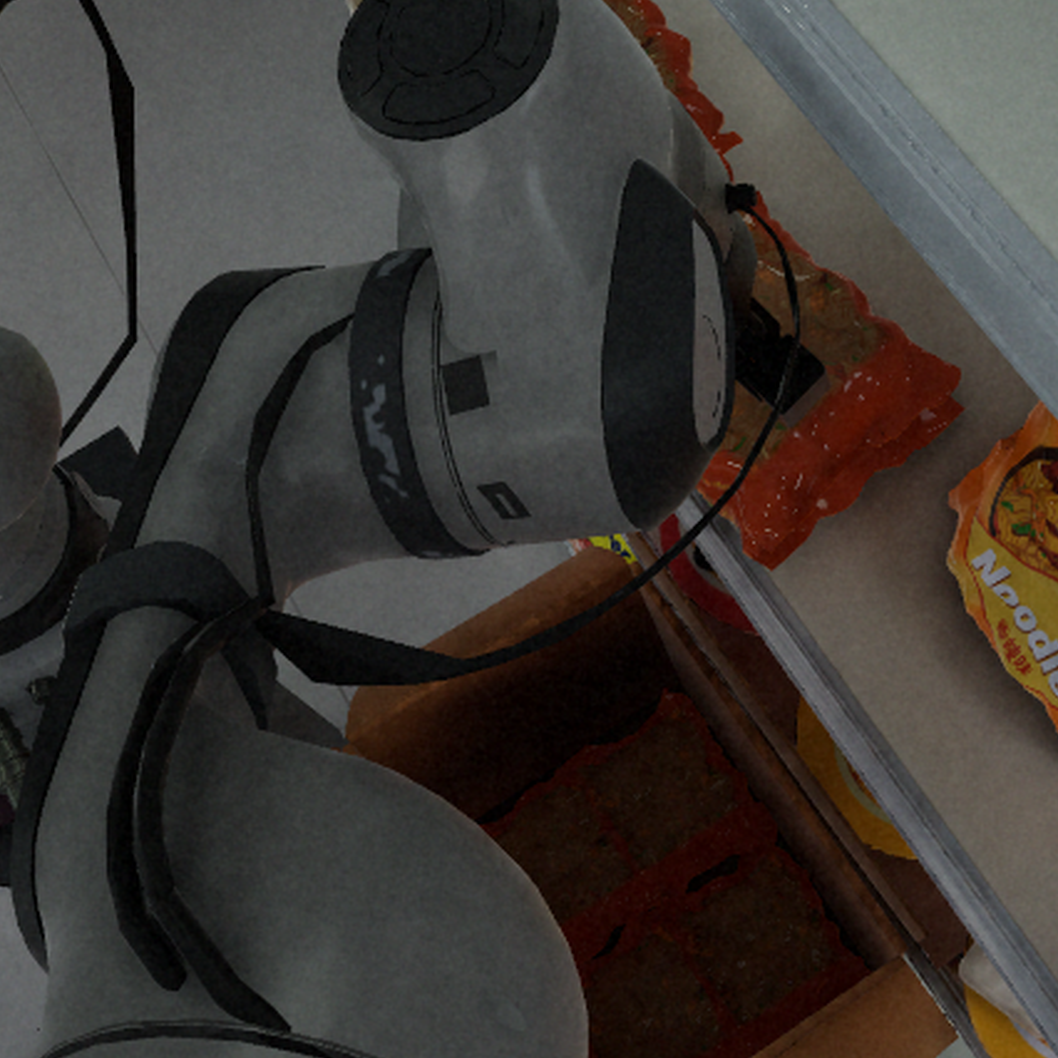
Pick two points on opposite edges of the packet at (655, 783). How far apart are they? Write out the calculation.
True span ~ 12.9 cm
Edges: (623, 738), (714, 864)
Span in pixels = sqrt((714 - 623)**2 + (864 - 738)**2) = 155 px
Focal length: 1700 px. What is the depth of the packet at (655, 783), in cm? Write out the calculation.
Distance from the camera = focal length * true span / span in pixels = 1700 * 12.9 / 155 = 141.5 cm
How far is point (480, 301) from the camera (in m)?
0.49
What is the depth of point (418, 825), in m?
0.34
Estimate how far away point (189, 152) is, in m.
2.02
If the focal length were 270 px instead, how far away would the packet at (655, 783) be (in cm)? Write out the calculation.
Distance from the camera = focal length * true span / span in pixels = 270 * 12.9 / 155 = 22.5 cm
